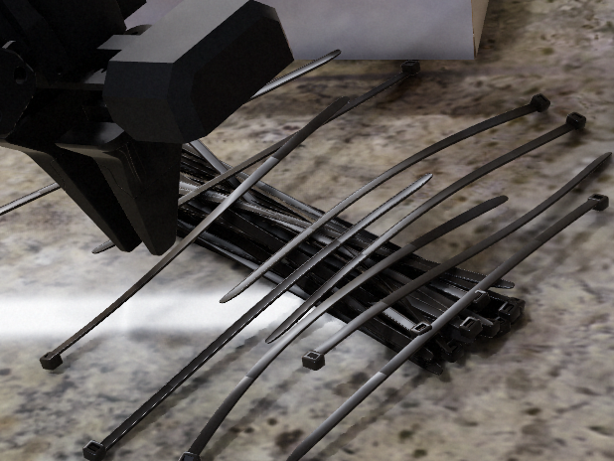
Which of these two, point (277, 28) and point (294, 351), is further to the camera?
point (294, 351)

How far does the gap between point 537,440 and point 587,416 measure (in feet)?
0.07

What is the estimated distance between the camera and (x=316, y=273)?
0.93m

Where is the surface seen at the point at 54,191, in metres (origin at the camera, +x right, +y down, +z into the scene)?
(-0.107, -0.017, 1.015)

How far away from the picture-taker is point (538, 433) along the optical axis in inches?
33.76

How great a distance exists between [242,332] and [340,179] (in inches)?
4.34

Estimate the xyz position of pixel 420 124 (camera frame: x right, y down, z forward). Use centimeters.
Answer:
(4.9, -4.6, 103.6)

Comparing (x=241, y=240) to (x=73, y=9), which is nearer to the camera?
(x=73, y=9)

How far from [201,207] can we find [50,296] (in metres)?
0.07

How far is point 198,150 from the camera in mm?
1007

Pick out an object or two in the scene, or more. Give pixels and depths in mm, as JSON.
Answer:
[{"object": "zip tie", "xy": [304, 133], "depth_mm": 1004}]

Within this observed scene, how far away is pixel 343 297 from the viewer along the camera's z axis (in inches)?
35.81

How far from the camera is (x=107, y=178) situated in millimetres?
905

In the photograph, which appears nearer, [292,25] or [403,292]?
[403,292]

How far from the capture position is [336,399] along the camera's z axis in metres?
0.88

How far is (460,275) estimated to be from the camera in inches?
36.34

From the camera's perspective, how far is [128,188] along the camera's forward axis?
90.2cm

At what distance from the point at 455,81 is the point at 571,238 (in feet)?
0.44
